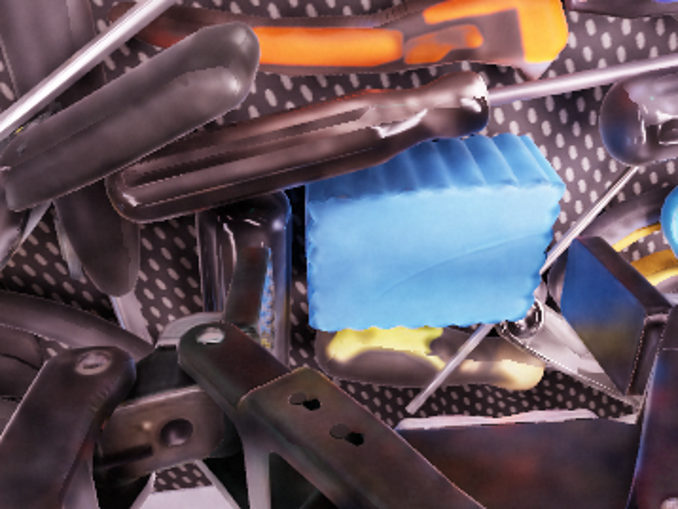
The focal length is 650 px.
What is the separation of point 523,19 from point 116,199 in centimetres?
10.5

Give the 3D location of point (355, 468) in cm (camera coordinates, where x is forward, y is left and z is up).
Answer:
(7.6, -0.2, -2.6)

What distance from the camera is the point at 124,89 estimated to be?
128 mm

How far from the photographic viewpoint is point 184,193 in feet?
0.516

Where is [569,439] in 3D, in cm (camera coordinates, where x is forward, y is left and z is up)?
(9.0, -3.3, -2.6)

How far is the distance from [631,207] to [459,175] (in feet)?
0.213

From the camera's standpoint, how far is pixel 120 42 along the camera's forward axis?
13.7 cm

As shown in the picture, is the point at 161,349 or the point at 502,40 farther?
the point at 502,40

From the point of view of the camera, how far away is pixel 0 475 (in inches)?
3.20

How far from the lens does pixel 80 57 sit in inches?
5.45

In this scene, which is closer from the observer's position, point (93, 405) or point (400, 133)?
point (93, 405)

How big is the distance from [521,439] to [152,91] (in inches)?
3.51

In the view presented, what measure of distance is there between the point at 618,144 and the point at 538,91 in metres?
0.023

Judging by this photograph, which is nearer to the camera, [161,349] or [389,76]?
[161,349]

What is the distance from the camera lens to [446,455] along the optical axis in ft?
0.287

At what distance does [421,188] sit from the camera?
0.157m

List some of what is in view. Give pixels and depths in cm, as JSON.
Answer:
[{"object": "black fluted screwdriver", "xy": [311, 137], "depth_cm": 15.6}]

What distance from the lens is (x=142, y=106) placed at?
0.407ft
